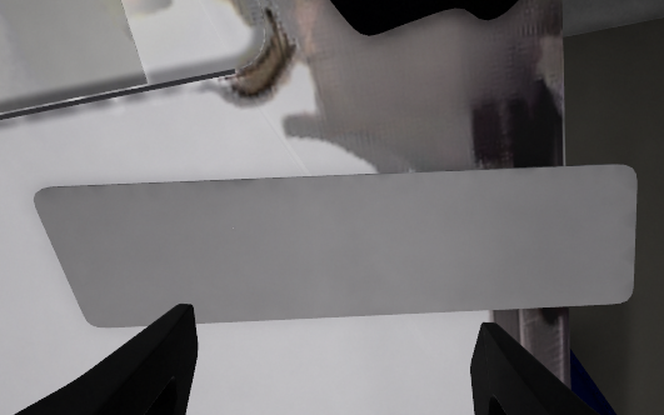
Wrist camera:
**Question:** For this image, is the camera closer to the surface at column 595, row 148 or not, when compared with the surface at column 128, row 183? True or false?
**Answer:** false

**Question:** Does the camera see the surface at column 395, row 78 at a greater distance than the surface at column 525, row 325? True or false?
**Answer:** false

**Question:** Taking 0.6 m as the threshold, is the light grey flat strip seen at column 492, row 264 beyond it from the camera? True or false?
**Answer:** false

**Question:** Using depth, how far is the surface at column 595, row 148 from the light grey flat strip seen at column 492, row 264?
**Answer:** 0.885 m

**Question:** Say the depth of the surface at column 627, row 276.
**Answer:** 0.272 m

**Question:** What's the distance from my viewpoint to the surface at column 144, row 223?
**Answer:** 0.256 m

